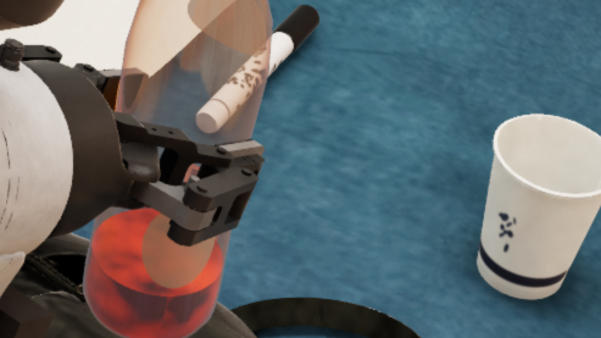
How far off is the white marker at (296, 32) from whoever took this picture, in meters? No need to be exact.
1.7 m.
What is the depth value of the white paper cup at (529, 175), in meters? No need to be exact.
1.6 m.
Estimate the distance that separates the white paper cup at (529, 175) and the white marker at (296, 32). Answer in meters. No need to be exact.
0.2 m.
